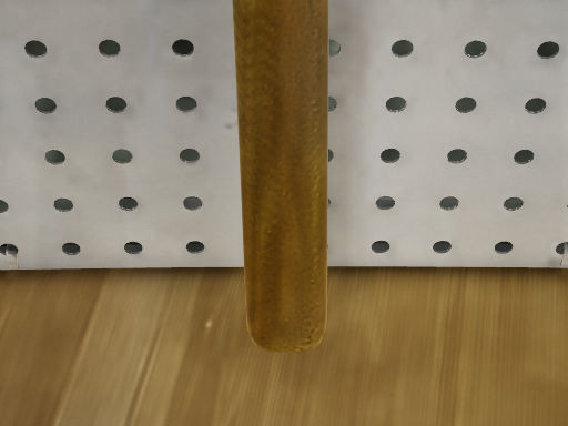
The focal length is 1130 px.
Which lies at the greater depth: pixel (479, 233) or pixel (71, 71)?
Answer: pixel (479, 233)
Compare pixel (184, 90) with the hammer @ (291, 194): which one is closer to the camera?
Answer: hammer @ (291, 194)
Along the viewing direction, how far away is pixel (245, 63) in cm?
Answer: 31.5
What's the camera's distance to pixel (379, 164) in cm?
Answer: 42.9
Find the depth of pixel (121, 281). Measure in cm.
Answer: 46.8
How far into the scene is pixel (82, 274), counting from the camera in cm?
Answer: 47.0
